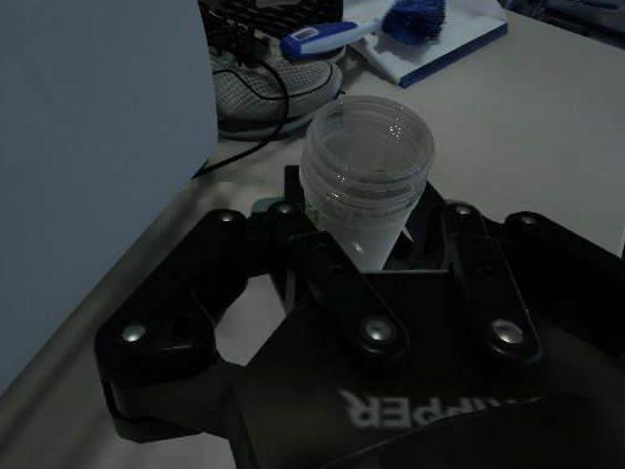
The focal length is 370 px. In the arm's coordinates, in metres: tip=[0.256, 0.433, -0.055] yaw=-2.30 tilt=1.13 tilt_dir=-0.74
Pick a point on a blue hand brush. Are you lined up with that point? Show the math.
Blue hand brush: at (396, 17)
Going straight down, the gripper lands at: (341, 205)
Error right in the picture ≈ 0.100 m
Error up in the picture ≈ 0.300 m
Picture right, in the arm's axes = (cos(yaw), sin(yaw)) = (cos(-2.30), sin(-2.30)) = (-0.666, -0.746)
Picture up, in the arm's axes = (-sin(yaw), cos(yaw)) = (0.746, -0.666)
Move = error right * picture right + error up * picture up = 0.100 * (-0.666, -0.746) + 0.300 * (0.746, -0.666) = (0.157, -0.274) m
Goal = tip + move = (0.256, 0.433) + (0.157, -0.274) = (0.413, 0.159) m
Length of the move = sqrt(0.157^2 + (-0.274)^2) = 0.316 m
Lined up (within 0.02 m)? 0.316 >= 0.02, so no
